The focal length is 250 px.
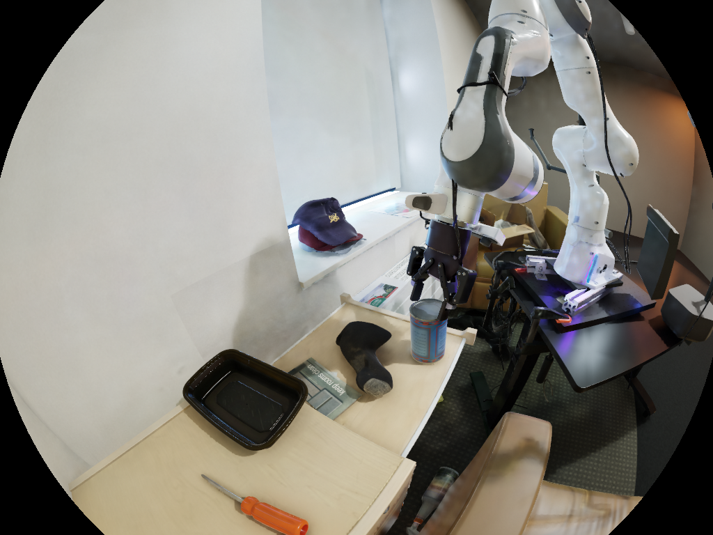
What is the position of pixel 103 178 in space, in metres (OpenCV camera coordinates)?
(-0.432, -0.152, 0.257)

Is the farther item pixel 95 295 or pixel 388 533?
pixel 388 533

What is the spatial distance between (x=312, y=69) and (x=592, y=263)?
4.291 feet

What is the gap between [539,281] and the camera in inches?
22.93

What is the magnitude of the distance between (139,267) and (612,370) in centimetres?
93.8

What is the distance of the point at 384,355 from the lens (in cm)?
51.8

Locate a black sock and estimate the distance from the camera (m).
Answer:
(356,352), 0.466 m

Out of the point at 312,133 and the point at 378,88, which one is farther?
the point at 378,88

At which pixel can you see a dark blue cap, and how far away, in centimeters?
(328, 212), 86.5 centimeters

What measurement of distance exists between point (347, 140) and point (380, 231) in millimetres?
594

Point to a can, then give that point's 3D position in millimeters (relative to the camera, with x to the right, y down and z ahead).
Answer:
[424, 352], at (133, 166, 465)

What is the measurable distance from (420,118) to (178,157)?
1554 mm

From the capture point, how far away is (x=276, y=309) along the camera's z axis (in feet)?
2.112

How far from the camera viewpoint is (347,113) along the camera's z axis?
117.7cm

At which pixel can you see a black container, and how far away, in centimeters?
[231,389], 39.8 centimeters

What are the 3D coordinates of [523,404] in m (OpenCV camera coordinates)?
(0.830, 0.681, 0.940)

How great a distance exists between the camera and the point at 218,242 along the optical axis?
1.572ft

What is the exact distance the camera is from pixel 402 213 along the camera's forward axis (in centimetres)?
121.7

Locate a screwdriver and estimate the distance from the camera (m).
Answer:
(282, 520), 0.178 m

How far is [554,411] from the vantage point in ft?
2.752

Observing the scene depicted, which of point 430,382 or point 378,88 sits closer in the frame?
point 430,382

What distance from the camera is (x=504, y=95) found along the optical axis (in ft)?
0.700
